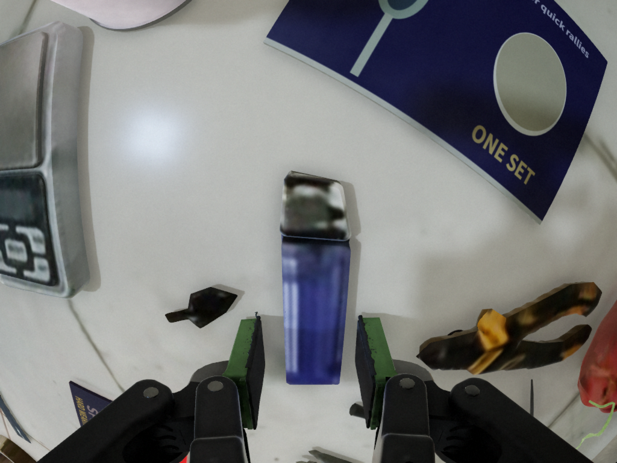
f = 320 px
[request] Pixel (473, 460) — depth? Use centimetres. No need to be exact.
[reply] 7 cm
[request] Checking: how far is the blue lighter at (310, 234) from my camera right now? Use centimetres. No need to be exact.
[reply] 10 cm
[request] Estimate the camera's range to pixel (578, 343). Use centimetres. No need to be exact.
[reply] 12 cm
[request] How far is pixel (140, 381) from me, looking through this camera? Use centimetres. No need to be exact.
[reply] 8 cm
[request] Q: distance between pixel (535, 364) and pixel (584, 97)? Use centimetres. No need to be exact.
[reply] 13 cm
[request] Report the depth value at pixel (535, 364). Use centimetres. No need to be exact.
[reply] 12 cm
